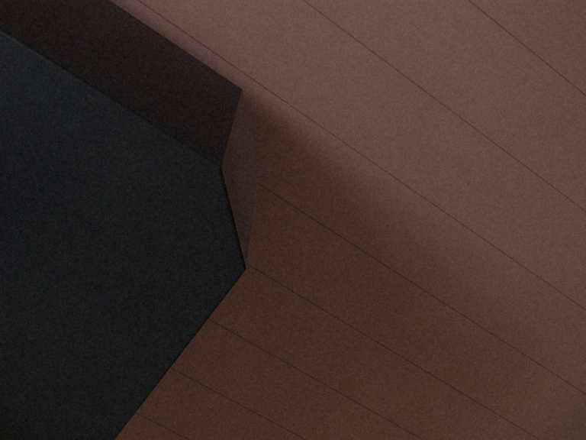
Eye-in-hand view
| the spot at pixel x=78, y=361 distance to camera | 53.3 centimeters. |
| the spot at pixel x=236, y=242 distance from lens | 48.3 centimeters. |
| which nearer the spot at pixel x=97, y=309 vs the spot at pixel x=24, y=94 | The spot at pixel x=24, y=94. |
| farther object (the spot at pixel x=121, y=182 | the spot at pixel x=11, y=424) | The spot at pixel x=11, y=424. |
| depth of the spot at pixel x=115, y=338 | 52.3 centimeters. |
